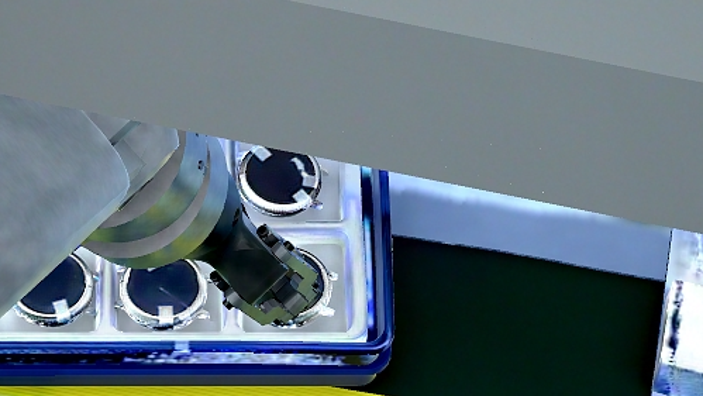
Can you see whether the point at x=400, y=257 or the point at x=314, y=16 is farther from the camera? the point at x=400, y=257
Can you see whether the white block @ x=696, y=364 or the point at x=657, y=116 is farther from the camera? the white block @ x=696, y=364
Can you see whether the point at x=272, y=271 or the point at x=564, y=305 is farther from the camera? the point at x=564, y=305
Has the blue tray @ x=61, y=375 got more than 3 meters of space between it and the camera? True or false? false
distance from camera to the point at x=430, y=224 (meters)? approx. 1.41 meters
